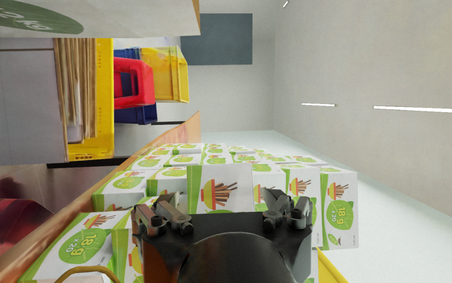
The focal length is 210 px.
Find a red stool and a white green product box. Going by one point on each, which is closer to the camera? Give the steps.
Red stool: at (143, 82), depth: about 120.6 cm
White green product box: at (342, 179), depth: about 37.1 cm
Compare the depths: 37.1 < 120.6
Closer: white green product box
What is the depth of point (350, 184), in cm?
37.2
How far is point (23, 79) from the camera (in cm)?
37.2
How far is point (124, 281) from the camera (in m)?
0.203
